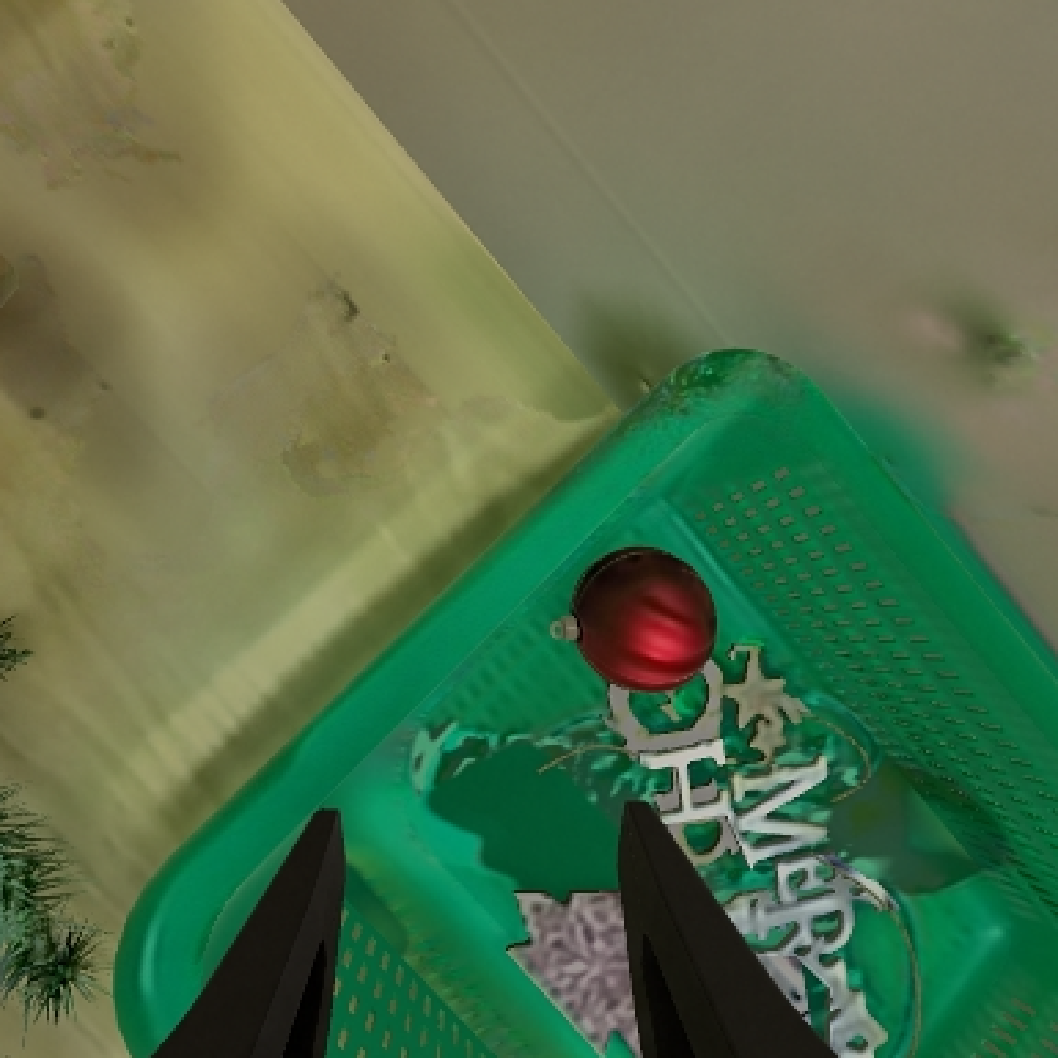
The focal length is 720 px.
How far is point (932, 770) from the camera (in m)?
0.30
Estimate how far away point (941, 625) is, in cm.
23.8
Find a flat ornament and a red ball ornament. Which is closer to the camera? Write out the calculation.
Flat ornament: pixel (765, 693), depth: about 30.8 cm
Red ball ornament: pixel (633, 647), depth: about 24.8 cm
Comparison: 24.8 < 30.8
Answer: red ball ornament
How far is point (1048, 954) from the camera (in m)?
0.31
